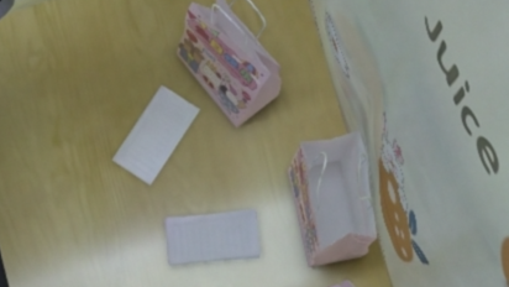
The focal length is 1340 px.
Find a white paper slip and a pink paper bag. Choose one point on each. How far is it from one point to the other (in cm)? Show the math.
White paper slip: at (192, 249), depth: about 200.0 cm
Pink paper bag: at (330, 198), depth: about 200.1 cm
Difference across the image: about 22.1 cm
Depth difference = 200.1 - 200.0 = 0.1 cm
Straight-line distance = sqrt(difference across the image^2 + depth difference^2) = sqrt(22.1^2 + 0.1^2) = 22.1 cm
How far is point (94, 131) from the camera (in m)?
2.034
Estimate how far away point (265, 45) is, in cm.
203.6
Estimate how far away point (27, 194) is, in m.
2.028
